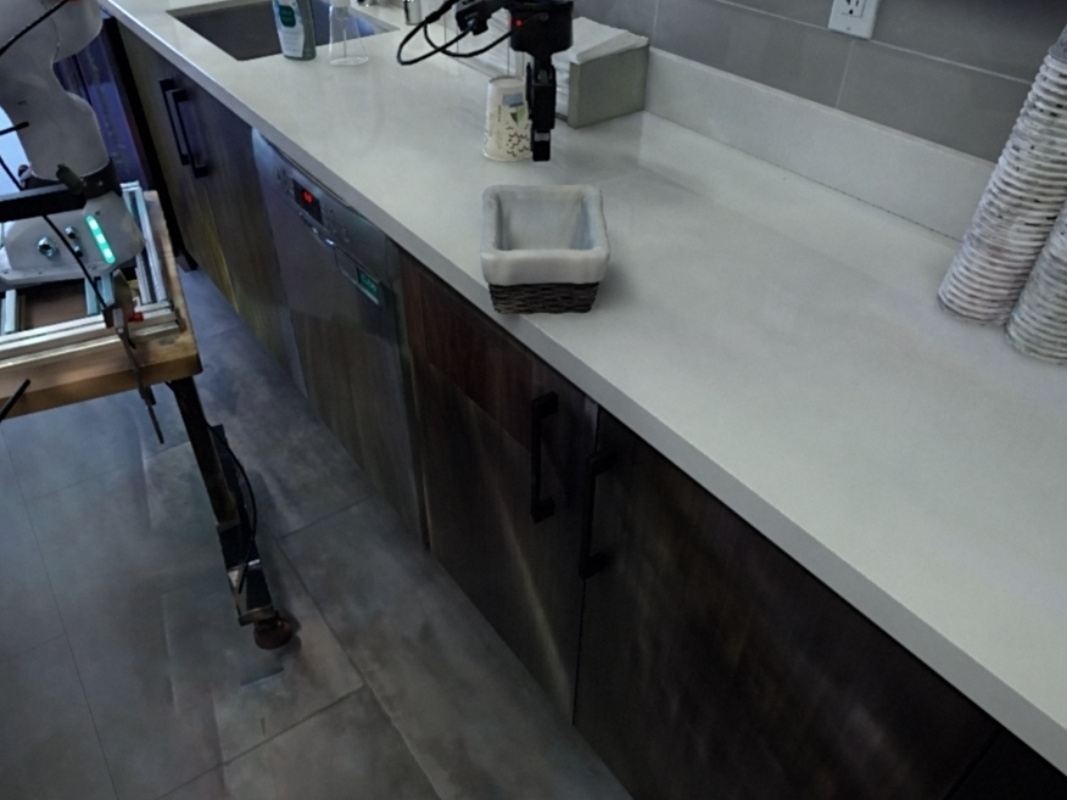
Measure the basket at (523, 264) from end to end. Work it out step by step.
True span ≈ 15.0 cm
Edge pixels: (480, 249), (609, 249)
Span in pixels = 609 - 480 = 129 px
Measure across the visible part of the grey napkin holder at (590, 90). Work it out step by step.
True span ≈ 11.5 cm
Edge pixels: (598, 58), (611, 119)
Span in pixels = sqrt((611 - 598)^2 + (119 - 58)^2) = 62 px
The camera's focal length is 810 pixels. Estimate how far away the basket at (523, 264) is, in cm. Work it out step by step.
Depth = focal length * true span / span in pixels = 810 * 15.0 / 129 = 94.2 cm
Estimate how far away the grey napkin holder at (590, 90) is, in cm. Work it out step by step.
Depth = focal length * true span / span in pixels = 810 * 11.5 / 62 = 150.2 cm
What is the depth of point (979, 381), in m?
0.873
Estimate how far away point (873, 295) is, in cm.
100.8
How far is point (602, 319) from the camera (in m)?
0.981
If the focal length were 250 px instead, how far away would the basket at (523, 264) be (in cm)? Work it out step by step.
Depth = focal length * true span / span in pixels = 250 * 15.0 / 129 = 29.1 cm
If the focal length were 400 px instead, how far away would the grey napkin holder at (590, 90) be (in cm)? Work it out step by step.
Depth = focal length * true span / span in pixels = 400 * 11.5 / 62 = 74.2 cm
